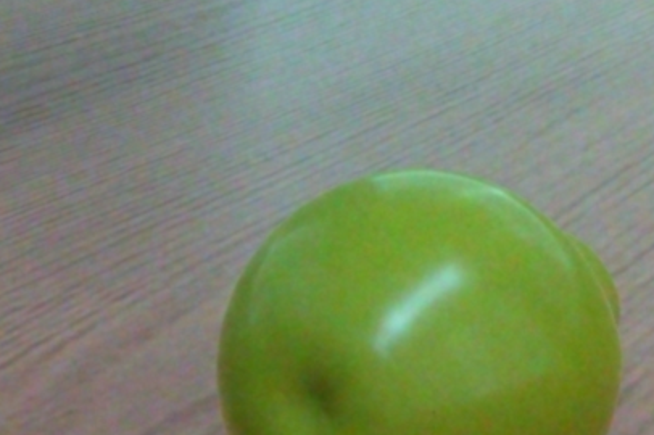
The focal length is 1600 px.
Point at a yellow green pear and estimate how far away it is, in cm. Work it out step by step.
Position in the image: (408, 281)
Opposite edges: (217, 344), (621, 344)
Span in pixels = 621 − 217 = 404 px
Real span ≈ 6.4 cm
Distance from the camera = focal length × real span / span in pixels = 1600 × 6.4 / 404 = 25.3 cm
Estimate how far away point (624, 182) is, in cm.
44.6
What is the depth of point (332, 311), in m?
0.24
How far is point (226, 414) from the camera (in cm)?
25.5
